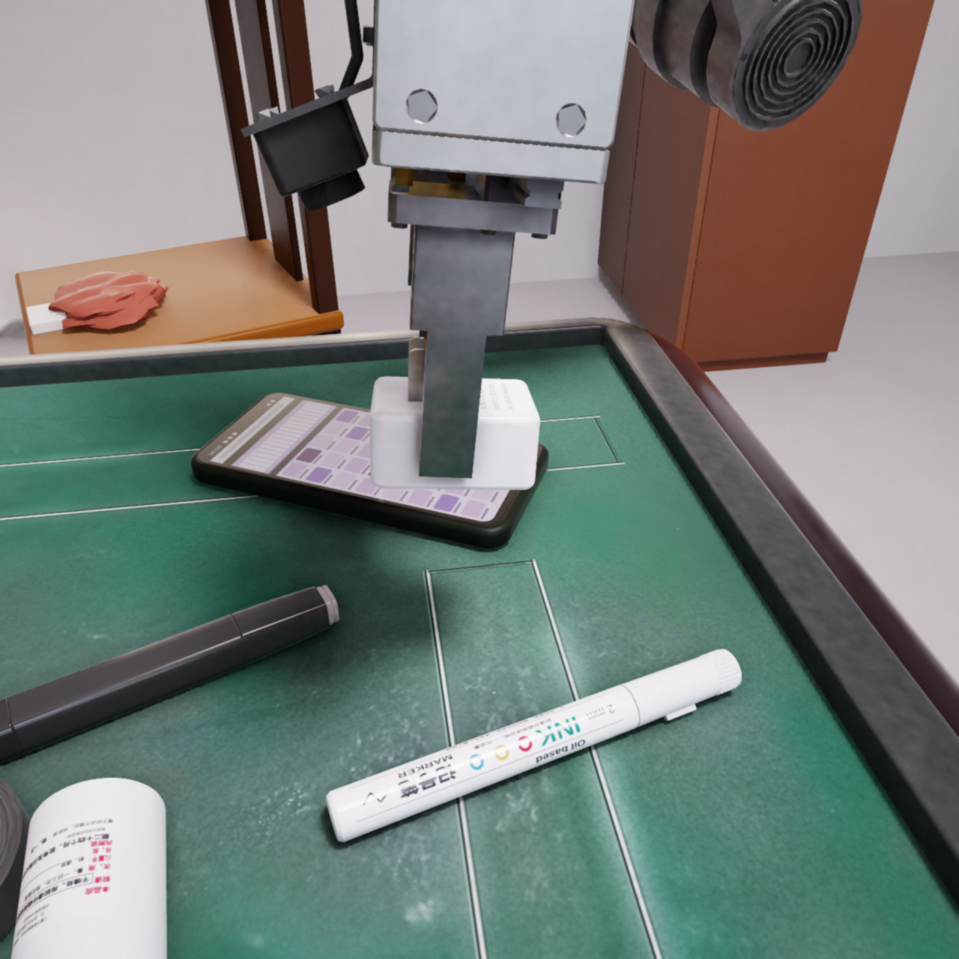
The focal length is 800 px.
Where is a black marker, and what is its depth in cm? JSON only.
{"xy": [114, 678], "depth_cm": 27.1}
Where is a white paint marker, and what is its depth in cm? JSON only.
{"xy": [466, 769], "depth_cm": 24.4}
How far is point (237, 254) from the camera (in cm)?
138.5
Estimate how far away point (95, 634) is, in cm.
30.9
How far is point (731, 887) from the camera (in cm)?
22.8
